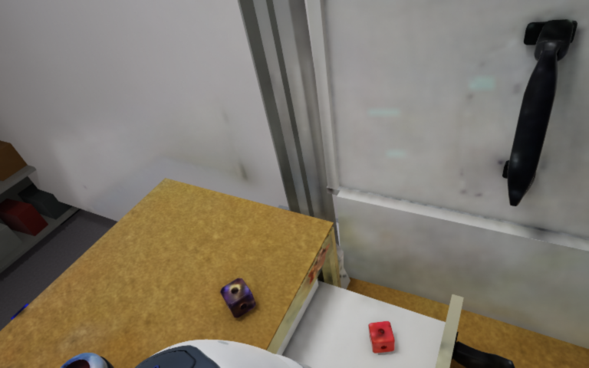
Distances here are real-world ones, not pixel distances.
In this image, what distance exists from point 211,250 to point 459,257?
41.2cm

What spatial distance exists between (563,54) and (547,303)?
420 mm

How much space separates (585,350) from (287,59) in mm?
674

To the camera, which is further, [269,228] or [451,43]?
[269,228]

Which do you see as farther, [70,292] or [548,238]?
[70,292]

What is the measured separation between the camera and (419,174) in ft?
1.853

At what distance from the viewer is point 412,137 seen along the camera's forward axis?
0.530 m

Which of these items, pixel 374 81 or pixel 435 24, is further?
pixel 374 81

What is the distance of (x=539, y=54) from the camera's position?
0.358 meters

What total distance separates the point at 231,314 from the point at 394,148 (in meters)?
0.339

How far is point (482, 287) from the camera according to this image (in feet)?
2.093

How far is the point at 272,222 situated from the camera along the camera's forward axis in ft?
2.147

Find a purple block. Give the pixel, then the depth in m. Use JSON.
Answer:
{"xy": [237, 304], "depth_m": 0.504}

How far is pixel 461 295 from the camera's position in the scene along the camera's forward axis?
2.233 feet

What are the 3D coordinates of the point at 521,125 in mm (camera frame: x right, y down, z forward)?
(239, -62, 392)

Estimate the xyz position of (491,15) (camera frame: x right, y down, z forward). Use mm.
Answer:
(209, -178, 393)

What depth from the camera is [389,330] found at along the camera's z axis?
0.559 metres

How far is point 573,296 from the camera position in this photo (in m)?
0.559

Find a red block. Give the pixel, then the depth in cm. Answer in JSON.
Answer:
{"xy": [383, 328], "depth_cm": 56.3}
